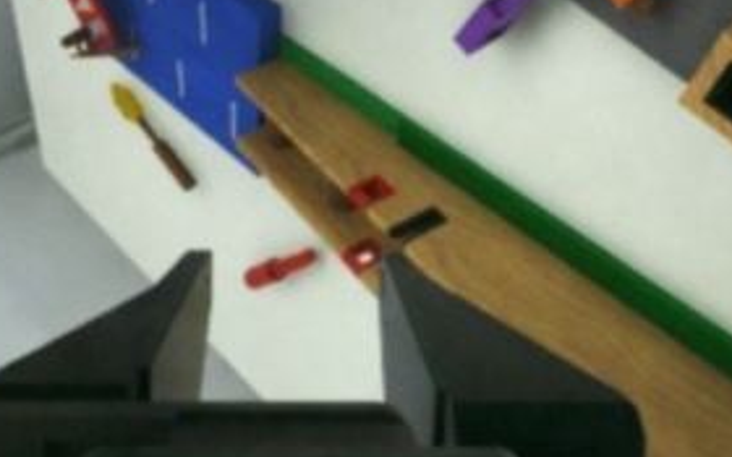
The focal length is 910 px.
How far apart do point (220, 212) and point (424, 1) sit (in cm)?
31.8

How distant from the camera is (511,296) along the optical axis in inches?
16.23

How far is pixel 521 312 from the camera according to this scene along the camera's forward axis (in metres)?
0.407

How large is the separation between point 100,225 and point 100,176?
3.29 inches

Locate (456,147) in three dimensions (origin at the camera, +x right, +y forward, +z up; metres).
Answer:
(0.044, 0.452, 0.041)

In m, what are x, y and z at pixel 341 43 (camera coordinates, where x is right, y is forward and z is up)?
(-0.013, 0.476, 0.099)

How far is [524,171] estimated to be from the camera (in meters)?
0.426

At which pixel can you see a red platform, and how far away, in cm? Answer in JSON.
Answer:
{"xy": [95, 30], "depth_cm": 57.6}

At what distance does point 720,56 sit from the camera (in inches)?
10.56

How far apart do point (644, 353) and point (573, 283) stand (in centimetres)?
4.2

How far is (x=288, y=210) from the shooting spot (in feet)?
1.992

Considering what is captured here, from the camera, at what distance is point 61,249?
89.8 cm

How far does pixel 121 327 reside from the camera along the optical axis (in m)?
0.144

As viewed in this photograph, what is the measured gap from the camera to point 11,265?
879 millimetres
